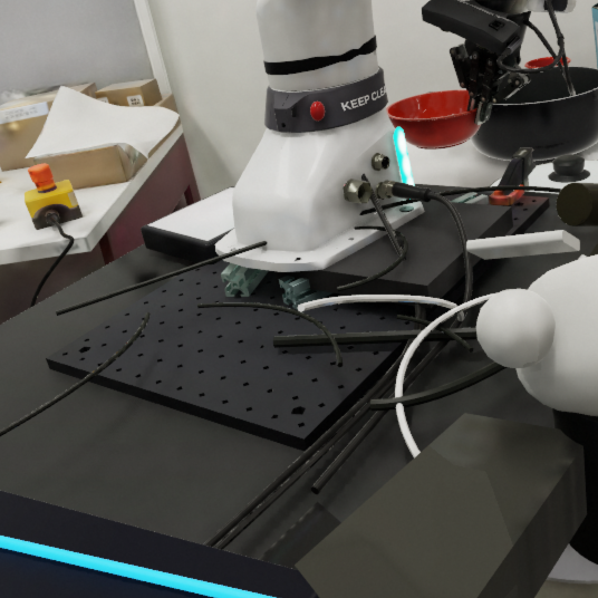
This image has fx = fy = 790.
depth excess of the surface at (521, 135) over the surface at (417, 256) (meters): 0.55
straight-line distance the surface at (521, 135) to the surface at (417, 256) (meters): 0.65
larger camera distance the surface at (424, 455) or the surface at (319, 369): surface at (319, 369)
